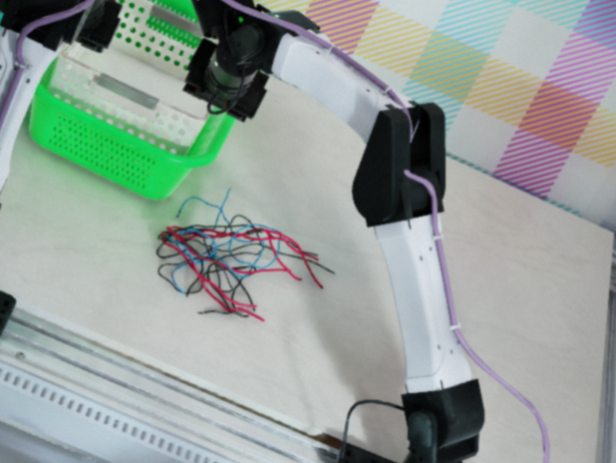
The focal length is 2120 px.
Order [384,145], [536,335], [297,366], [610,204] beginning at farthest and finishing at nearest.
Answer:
[610,204] > [536,335] > [297,366] > [384,145]

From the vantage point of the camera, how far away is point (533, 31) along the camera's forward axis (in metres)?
2.998

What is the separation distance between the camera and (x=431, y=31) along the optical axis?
302.1cm

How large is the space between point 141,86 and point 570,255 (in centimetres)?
66.1

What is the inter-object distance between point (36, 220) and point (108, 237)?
9.3cm

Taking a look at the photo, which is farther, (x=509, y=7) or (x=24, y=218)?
(x=509, y=7)

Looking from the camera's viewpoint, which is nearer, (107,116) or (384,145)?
(384,145)

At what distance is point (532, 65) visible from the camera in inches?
119.18

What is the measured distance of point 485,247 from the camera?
2952 mm

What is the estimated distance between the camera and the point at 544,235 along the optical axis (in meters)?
3.037

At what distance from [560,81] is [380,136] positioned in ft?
2.447

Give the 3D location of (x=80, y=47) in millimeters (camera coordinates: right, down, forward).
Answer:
(-304, -245, 2828)

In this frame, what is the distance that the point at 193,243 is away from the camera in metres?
2.690

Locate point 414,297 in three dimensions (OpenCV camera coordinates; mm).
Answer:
(119, 74, 2384)

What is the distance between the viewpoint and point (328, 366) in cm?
260.9

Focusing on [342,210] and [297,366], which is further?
[342,210]

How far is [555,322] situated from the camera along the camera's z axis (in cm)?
288.1

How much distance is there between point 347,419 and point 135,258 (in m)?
0.364

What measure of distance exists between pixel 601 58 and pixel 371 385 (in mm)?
675

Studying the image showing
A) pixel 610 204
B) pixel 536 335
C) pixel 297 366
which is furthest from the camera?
pixel 610 204

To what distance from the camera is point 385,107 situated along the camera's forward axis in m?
2.368

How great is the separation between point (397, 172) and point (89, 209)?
48.4 cm

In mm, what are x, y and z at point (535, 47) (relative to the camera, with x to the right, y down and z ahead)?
(323, -261, 3011)
